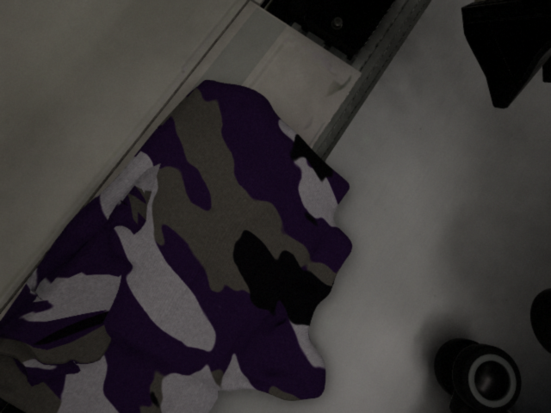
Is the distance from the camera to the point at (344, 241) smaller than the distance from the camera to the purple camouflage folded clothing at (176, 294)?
No

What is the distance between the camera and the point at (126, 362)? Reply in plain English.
The estimated depth of the point at (126, 362) from the camera is 29.2cm.

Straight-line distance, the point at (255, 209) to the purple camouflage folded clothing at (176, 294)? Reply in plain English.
distance from the point at (255, 209) to the purple camouflage folded clothing at (176, 294) is roughly 8.8cm

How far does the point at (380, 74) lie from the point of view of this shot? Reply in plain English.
The distance from the camera to the point at (380, 74) is 44.0cm.

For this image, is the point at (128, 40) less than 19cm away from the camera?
No

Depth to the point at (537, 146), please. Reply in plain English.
The point at (537, 146) is at a depth of 42.8cm.

